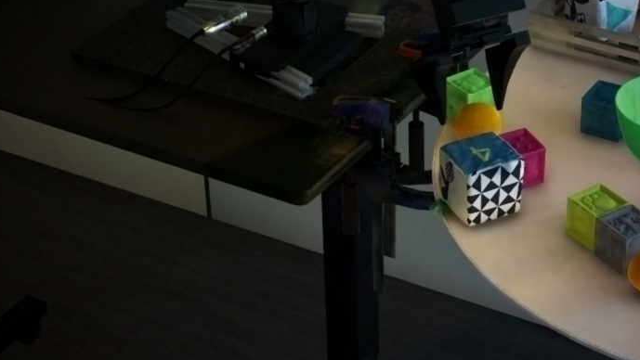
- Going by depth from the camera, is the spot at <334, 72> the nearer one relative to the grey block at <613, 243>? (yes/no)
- no
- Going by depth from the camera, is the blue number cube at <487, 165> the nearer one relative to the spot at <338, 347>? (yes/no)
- yes
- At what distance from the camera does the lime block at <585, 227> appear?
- 2.27 m
